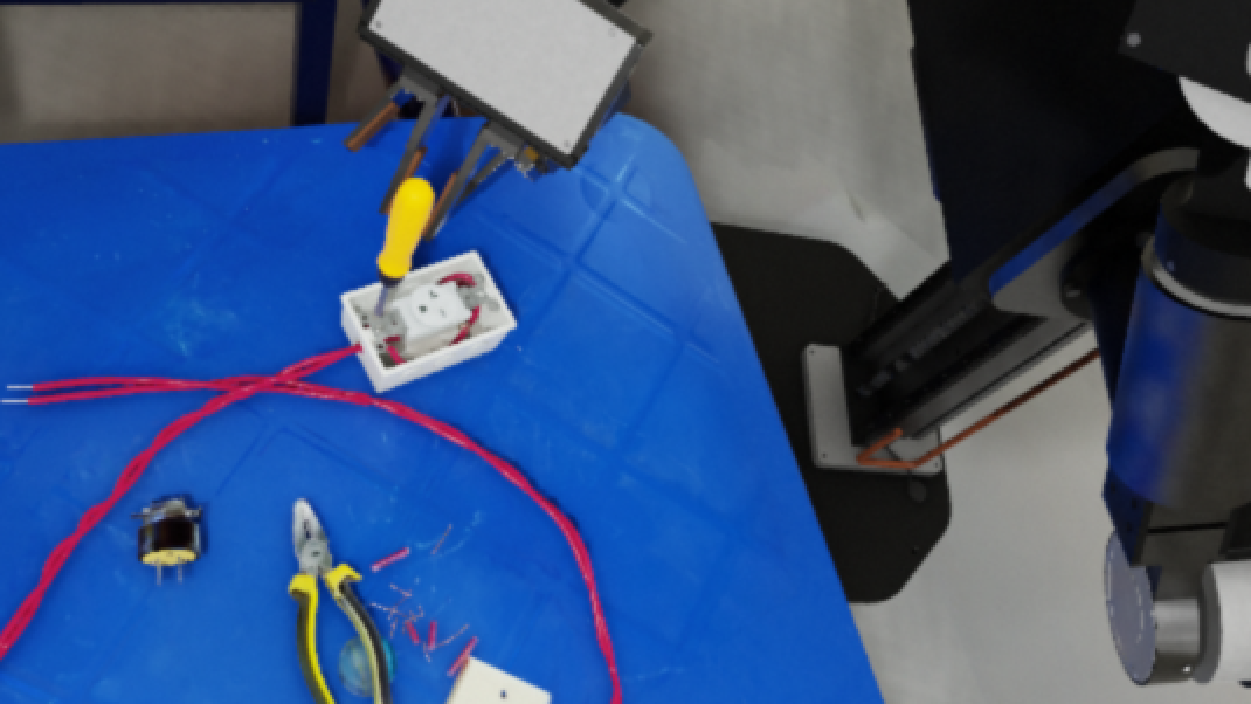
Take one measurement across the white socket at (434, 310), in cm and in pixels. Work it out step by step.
Actual size ≈ 9.3 cm
Edge pixels: (369, 327), (488, 296)
Size in pixels = √((488 − 369)² + (327 − 296)²) = 123 px
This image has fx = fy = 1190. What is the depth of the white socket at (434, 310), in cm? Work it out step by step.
Distance from the camera = focal length × actual size ÷ size in pixels = 1190 × 9.3 ÷ 123 = 90.0 cm
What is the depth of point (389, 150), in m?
0.969
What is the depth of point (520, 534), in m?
0.895
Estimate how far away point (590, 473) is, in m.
0.937
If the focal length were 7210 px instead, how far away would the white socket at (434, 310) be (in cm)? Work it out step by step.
Distance from the camera = focal length × actual size ÷ size in pixels = 7210 × 9.3 ÷ 123 = 545.1 cm
